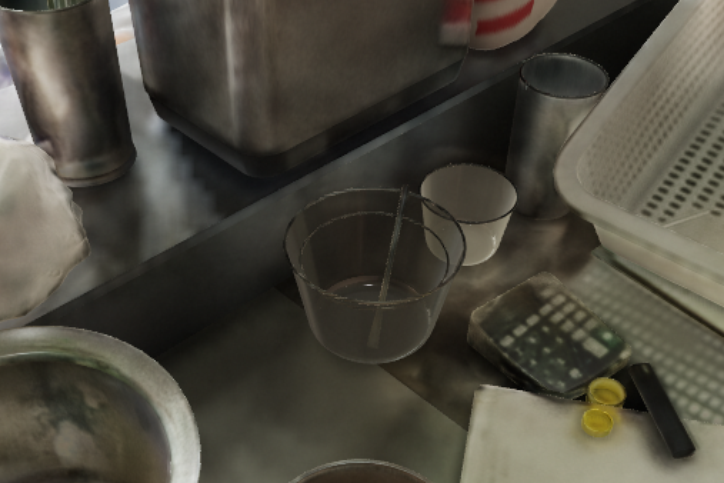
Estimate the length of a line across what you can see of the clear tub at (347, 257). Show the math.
Real size ≈ 18.1 cm
Opposite edges: (354, 187), (412, 352)
Size in the image = √((412 - 354)² + (352 - 187)²) = 175 px
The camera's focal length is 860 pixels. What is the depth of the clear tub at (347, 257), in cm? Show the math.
Depth = focal length · real size / size in the image = 860 · 18.1 / 175 = 88.9 cm
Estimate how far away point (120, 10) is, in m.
1.20
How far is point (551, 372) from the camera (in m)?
0.83
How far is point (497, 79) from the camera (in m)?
0.99
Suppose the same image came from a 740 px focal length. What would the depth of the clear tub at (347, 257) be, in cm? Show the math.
Depth = focal length · real size / size in the image = 740 · 18.1 / 175 = 76.5 cm
